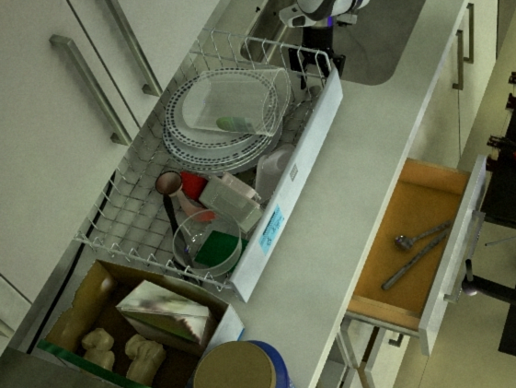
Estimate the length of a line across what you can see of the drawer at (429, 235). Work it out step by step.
True size ~ 41.2 cm
Edge pixels: (392, 330), (456, 168)
Size in pixels = sqrt((456 - 392)**2 + (330 - 168)**2) = 174 px
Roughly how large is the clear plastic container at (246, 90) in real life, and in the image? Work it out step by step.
True size ~ 22.5 cm
Edge pixels: (187, 93), (287, 103)
Size in pixels = sqrt((287 - 187)**2 + (103 - 93)**2) = 100 px
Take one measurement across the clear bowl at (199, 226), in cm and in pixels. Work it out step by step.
True size ~ 14.9 cm
Edge pixels: (172, 242), (241, 242)
Size in pixels = 241 - 172 = 69 px
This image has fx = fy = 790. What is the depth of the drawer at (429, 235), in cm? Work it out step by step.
Distance = focal length * true size / size in pixels = 790 * 41.2 / 174 = 187.1 cm
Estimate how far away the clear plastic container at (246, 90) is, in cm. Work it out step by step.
Distance = focal length * true size / size in pixels = 790 * 22.5 / 100 = 177.8 cm
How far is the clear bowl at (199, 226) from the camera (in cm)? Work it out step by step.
Distance = focal length * true size / size in pixels = 790 * 14.9 / 69 = 170.6 cm
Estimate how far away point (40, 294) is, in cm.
170.4
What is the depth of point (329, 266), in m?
1.690
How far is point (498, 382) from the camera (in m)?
2.367
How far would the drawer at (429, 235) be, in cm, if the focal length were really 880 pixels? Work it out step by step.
Distance = focal length * true size / size in pixels = 880 * 41.2 / 174 = 208.4 cm
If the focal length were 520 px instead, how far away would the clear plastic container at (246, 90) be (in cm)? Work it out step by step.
Distance = focal length * true size / size in pixels = 520 * 22.5 / 100 = 117.0 cm
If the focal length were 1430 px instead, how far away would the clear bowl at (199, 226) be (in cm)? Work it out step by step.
Distance = focal length * true size / size in pixels = 1430 * 14.9 / 69 = 308.8 cm
